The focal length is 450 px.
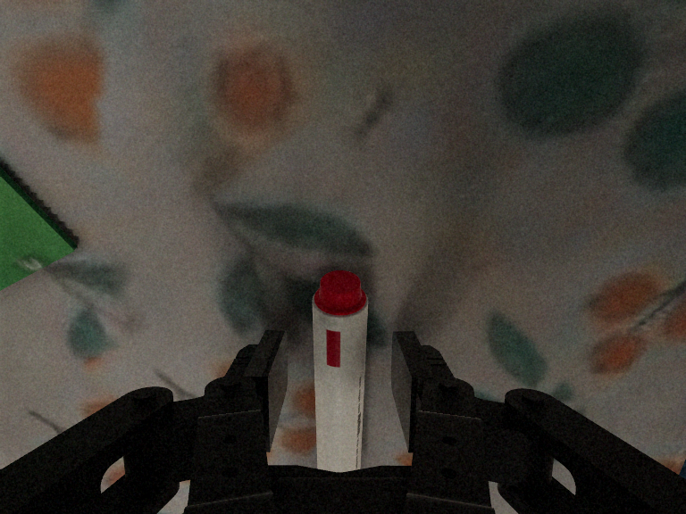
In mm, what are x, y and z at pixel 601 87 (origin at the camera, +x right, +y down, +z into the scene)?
(66, -43, 116)

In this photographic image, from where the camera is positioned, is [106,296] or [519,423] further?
[106,296]

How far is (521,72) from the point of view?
0.114 m

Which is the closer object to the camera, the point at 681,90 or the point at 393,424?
the point at 681,90

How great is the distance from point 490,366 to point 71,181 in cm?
15.3

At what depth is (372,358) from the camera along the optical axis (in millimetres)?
168

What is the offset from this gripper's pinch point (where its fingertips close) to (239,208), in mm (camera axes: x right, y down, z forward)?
(-29, -50, -16)

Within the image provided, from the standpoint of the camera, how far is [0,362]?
0.553 feet

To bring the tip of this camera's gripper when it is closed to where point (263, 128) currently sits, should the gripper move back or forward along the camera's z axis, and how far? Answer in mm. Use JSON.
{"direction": "back", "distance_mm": 29}

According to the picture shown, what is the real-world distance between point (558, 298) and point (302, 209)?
91 millimetres

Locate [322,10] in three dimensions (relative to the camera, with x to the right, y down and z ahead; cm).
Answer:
(-0.5, -5.8, 10.7)

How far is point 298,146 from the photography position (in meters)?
0.125

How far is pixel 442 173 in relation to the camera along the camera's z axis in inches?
5.07

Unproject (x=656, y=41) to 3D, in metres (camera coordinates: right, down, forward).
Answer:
(0.076, -0.052, 0.110)

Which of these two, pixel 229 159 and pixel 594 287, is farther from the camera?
pixel 594 287

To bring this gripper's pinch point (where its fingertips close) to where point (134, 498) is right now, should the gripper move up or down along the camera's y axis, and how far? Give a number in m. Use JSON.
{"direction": "down", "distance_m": 0.018}

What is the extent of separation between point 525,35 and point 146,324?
5.72 inches

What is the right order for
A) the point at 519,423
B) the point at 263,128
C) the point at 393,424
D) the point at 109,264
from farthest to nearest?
the point at 393,424 > the point at 109,264 > the point at 263,128 > the point at 519,423

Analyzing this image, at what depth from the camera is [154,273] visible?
0.148 metres

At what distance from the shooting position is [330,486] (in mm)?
78

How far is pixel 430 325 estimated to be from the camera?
0.159 metres

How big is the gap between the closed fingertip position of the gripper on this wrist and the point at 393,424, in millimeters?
56

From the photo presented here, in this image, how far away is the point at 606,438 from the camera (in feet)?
0.297

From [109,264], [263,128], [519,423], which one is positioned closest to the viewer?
[519,423]

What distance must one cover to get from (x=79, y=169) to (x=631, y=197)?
0.522ft

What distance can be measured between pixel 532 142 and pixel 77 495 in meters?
0.131

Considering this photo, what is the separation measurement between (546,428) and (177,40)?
0.122 meters
